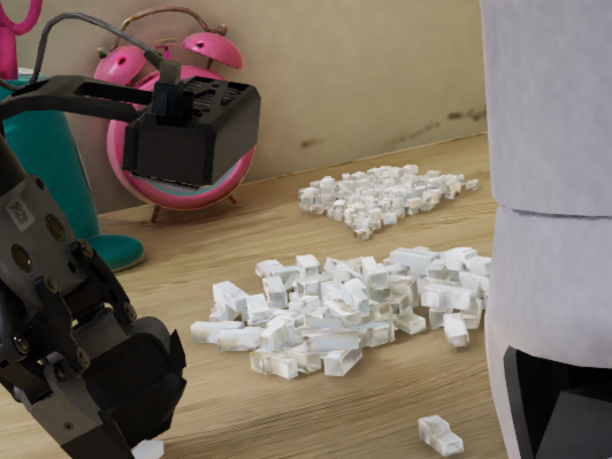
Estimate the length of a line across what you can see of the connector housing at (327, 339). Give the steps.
Actual span ≈ 2.6 cm
Opposite edges: (302, 342), (357, 336)
Span in the image = √((357 − 302)² + (342 − 336)²) = 55 px
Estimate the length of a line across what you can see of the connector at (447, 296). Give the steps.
Actual span ≈ 2.7 cm
Opposite edges: (421, 293), (476, 301)
Span in the image = √((476 − 421)² + (301 − 293)²) = 56 px
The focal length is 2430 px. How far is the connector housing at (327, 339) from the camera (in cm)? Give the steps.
Distance from the camera = focal length × actual span / span in the image = 2430 × 2.6 / 55 = 114.9 cm
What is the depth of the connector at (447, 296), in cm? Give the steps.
Distance from the camera = focal length × actual span / span in the image = 2430 × 2.7 / 56 = 117.2 cm
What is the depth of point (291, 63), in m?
1.442
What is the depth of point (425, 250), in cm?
125.5
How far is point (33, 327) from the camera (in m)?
0.991
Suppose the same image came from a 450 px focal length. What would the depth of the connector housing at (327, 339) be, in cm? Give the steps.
Distance from the camera = focal length × actual span / span in the image = 450 × 2.6 / 55 = 21.3 cm
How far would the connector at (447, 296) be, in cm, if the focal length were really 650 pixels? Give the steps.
Distance from the camera = focal length × actual span / span in the image = 650 × 2.7 / 56 = 31.3 cm
